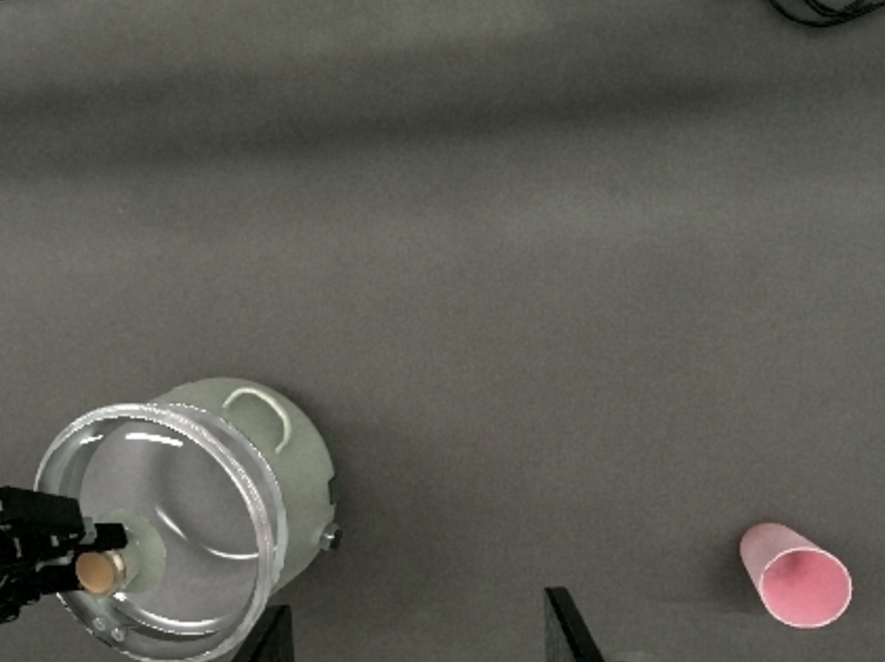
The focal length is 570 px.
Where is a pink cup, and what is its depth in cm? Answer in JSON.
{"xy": [791, 578], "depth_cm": 58.2}
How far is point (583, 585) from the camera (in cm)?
63.9
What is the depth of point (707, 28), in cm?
55.8
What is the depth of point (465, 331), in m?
0.629
